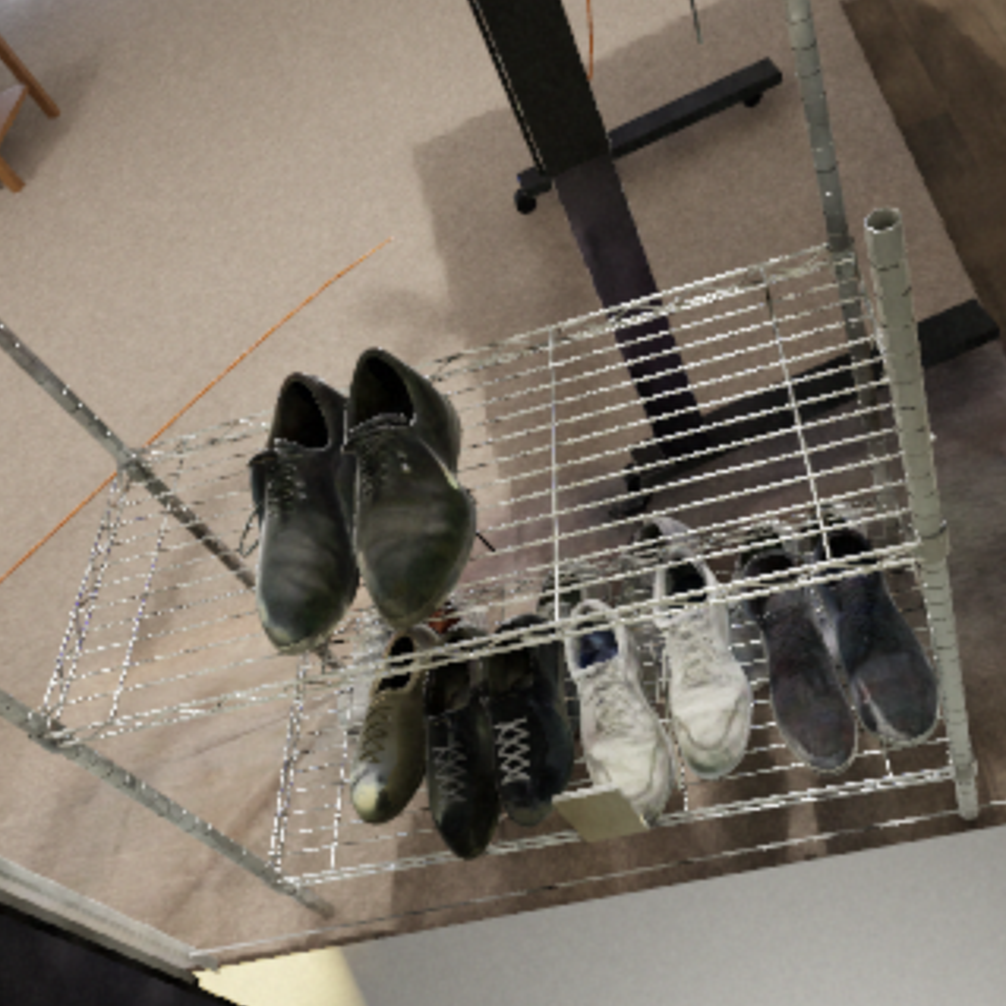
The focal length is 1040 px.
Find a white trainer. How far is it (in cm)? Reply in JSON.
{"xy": [698, 657], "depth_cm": 126.5}
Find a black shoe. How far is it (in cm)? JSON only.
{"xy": [427, 525], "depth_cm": 96.1}
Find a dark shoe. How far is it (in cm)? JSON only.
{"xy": [890, 660], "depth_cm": 119.7}
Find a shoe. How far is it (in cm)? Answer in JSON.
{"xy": [316, 493], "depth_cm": 102.6}
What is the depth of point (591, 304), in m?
2.108
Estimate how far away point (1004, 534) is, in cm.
148.3
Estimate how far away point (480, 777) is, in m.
1.299
